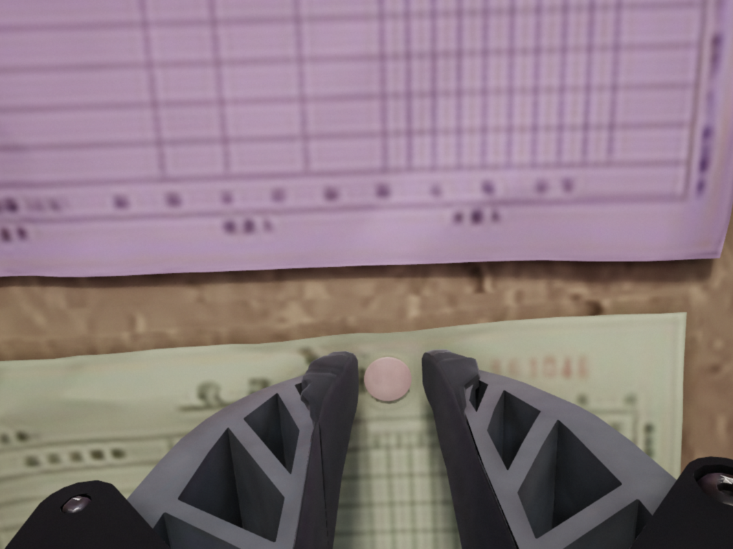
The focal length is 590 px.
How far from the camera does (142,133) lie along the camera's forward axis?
11.7 cm

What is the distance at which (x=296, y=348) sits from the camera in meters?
0.130

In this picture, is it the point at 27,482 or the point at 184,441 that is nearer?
the point at 184,441

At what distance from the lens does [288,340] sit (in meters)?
0.132

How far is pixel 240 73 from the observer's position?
0.377 ft

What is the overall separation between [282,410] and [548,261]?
0.221ft

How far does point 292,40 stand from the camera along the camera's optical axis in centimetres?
11.4

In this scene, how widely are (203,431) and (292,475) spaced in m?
0.018

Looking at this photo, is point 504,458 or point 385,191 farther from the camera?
point 385,191

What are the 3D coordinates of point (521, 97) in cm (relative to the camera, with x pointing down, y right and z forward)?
(-3.5, 3.0, 11.6)

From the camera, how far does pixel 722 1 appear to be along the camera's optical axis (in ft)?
0.361

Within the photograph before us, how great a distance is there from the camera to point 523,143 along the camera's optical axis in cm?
11.7

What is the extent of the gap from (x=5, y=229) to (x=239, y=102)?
56 mm

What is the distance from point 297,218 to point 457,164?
35 millimetres

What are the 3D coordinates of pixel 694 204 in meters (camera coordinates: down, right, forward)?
(-0.014, 0.067, 0.119)

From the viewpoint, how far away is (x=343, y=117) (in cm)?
11.7

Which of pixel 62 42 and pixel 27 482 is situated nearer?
pixel 62 42

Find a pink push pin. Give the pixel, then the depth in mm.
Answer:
[379, 383], 130 mm
